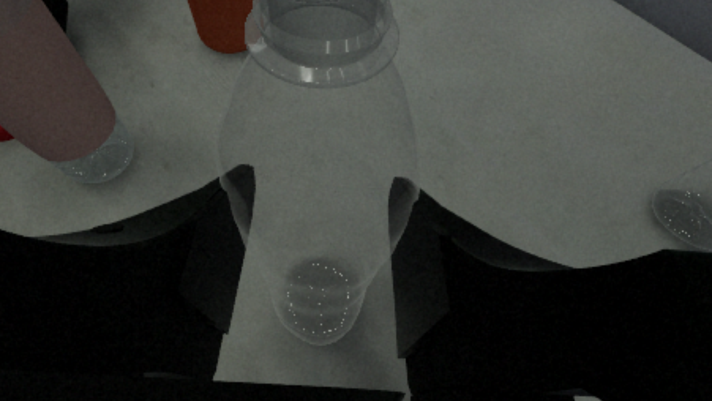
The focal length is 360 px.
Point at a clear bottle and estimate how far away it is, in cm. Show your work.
Pixel: (346, 190)
Opposite edges: (216, 132), (416, 132)
Size in the image = 416 - 216 = 200 px
Actual size ~ 5.1 cm
Depth = focal length * actual size / size in the image = 360 * 5.1 / 200 = 9.2 cm
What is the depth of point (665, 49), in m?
0.377
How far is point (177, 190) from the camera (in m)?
0.282
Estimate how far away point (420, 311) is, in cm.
9.4
